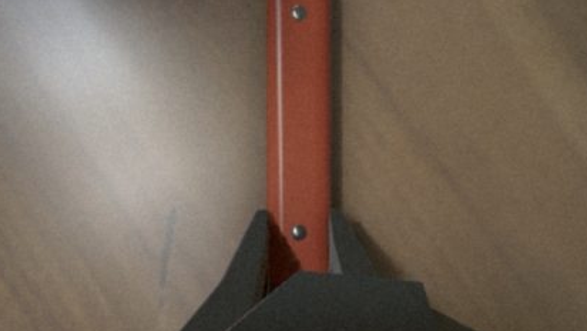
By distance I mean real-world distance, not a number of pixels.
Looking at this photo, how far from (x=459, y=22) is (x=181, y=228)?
9.6cm

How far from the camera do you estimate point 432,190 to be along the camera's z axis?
0.15 meters

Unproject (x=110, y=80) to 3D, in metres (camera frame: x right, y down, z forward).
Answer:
(-0.051, -0.024, 0.148)

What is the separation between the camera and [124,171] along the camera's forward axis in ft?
0.48

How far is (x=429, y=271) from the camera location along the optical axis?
145mm

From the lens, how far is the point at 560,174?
0.15m

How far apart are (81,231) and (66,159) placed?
2.1cm

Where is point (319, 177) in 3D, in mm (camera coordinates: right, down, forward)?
(7, 3, 136)

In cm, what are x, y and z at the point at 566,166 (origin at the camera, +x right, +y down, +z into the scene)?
(7.5, 0.0, 14.6)

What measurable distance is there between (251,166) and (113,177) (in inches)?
1.53

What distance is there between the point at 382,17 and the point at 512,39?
3.6cm

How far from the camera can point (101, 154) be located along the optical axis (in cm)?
14.7

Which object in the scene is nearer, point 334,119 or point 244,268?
point 244,268

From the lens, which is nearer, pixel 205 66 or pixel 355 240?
pixel 355 240

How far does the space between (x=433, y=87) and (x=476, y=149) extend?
0.068ft

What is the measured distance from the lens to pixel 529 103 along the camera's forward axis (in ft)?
0.48

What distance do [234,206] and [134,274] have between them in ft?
0.11

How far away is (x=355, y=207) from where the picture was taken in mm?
146

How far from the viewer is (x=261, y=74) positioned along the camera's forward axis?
148 mm

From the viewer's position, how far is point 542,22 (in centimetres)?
14.8

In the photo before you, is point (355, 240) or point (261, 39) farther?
point (261, 39)
